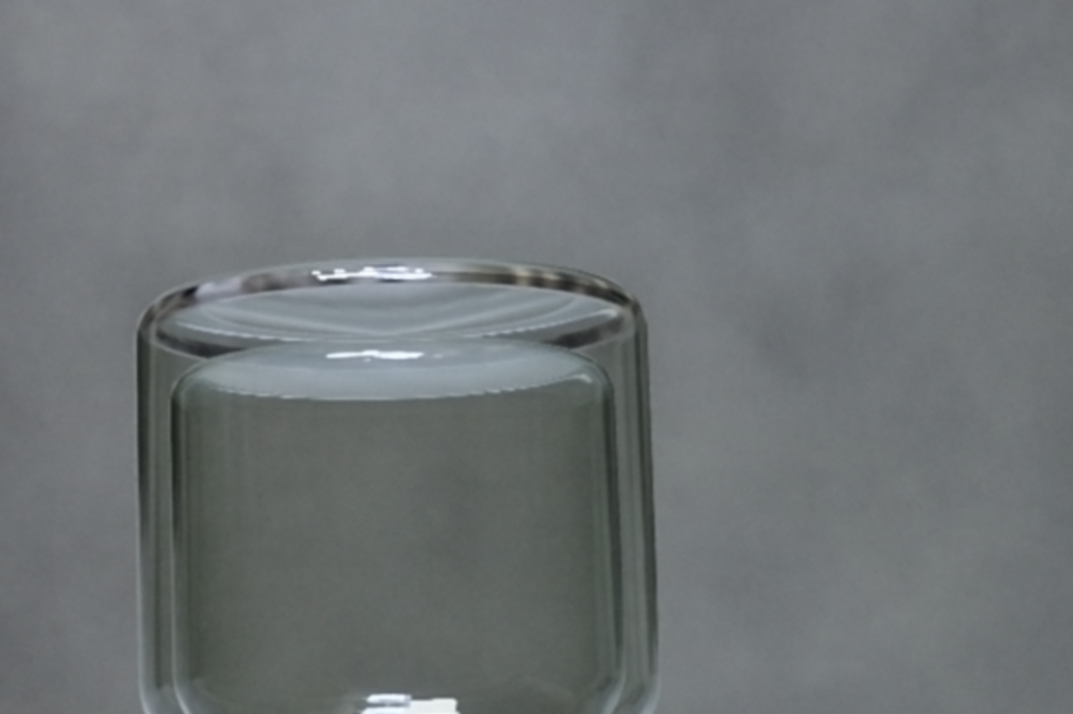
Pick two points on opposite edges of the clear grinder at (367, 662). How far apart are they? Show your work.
Physical size ≈ 4.4 cm
Edge pixels: (139, 668), (660, 656)
Size in the image = √((660 − 139)² + (668 − 656)²) = 521 px
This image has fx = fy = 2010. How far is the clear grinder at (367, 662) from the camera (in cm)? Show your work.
Depth = focal length × physical size / size in the image = 2010 × 4.4 / 521 = 17.0 cm
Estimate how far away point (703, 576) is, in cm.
24.3
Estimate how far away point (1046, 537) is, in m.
0.24
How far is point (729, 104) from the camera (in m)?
0.22
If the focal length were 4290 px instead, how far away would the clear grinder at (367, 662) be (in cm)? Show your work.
Depth = focal length × physical size / size in the image = 4290 × 4.4 / 521 = 36.2 cm
